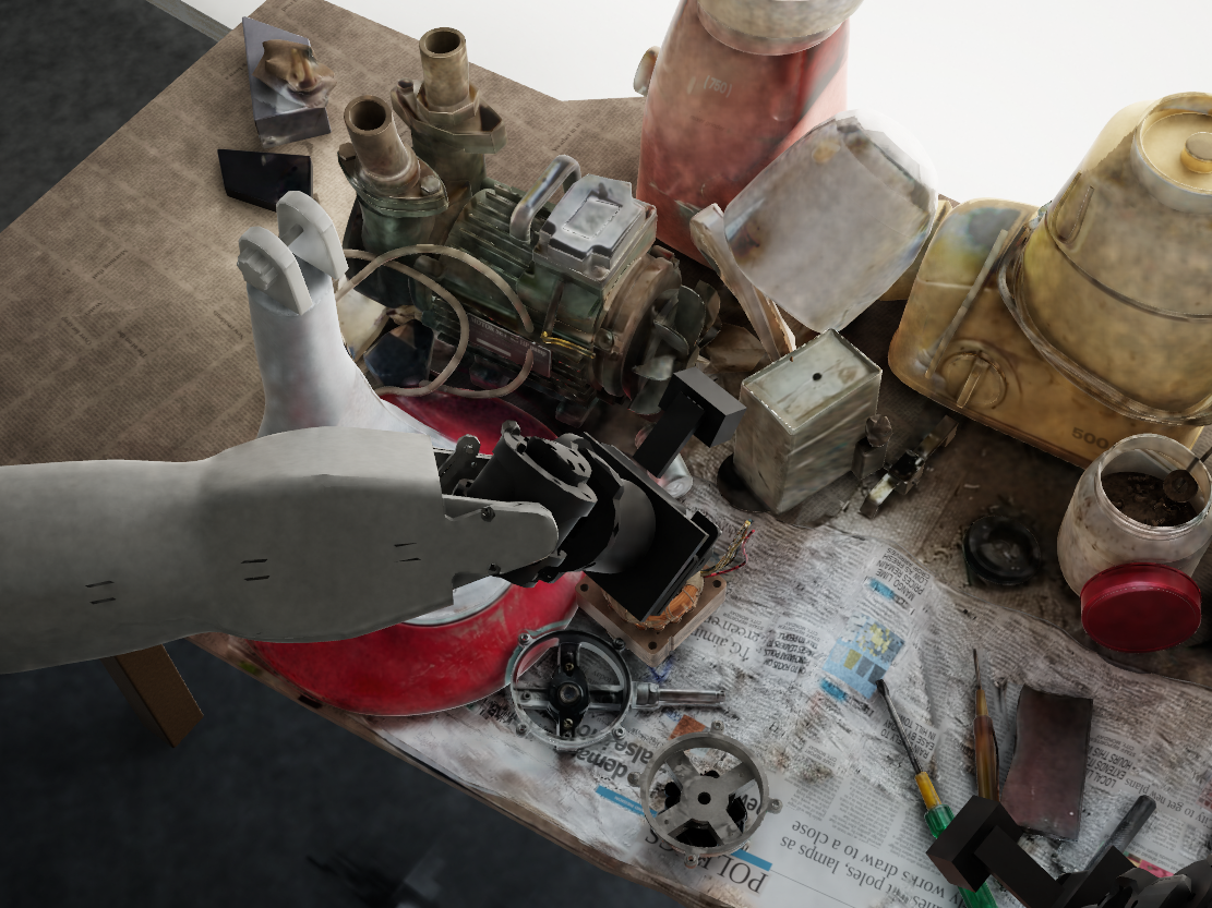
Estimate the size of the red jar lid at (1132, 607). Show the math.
Real size: about 7.4 cm
Endpoints: (1081, 607), (1200, 607)
Size in the image = 1200 - 1081 = 119 px
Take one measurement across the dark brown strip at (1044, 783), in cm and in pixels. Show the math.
Real size: about 9.7 cm
Endpoints: (1036, 834), (1061, 694)
Size in the image = sqrt((1061 - 1036)^2 + (834 - 694)^2) = 142 px
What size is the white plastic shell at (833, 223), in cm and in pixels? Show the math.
Real size: about 16.1 cm
Endpoints: (735, 296), (927, 154)
Size in the image = sqrt((927 - 735)^2 + (296 - 154)^2) = 239 px
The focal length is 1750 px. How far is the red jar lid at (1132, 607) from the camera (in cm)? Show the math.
Depth = focal length * real size / size in the image = 1750 * 7.4 / 119 = 108.8 cm
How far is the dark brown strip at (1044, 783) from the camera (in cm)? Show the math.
Depth = focal length * real size / size in the image = 1750 * 9.7 / 142 = 119.5 cm
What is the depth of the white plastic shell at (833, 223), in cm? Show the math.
Depth = focal length * real size / size in the image = 1750 * 16.1 / 239 = 117.9 cm
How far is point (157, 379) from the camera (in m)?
1.323
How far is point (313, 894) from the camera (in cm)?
187.4
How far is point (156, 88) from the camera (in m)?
2.472
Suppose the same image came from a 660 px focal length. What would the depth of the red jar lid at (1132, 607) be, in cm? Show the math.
Depth = focal length * real size / size in the image = 660 * 7.4 / 119 = 41.0 cm
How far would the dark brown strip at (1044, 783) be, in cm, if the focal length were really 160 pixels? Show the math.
Depth = focal length * real size / size in the image = 160 * 9.7 / 142 = 10.9 cm
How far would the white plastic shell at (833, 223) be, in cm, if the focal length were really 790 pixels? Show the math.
Depth = focal length * real size / size in the image = 790 * 16.1 / 239 = 53.2 cm
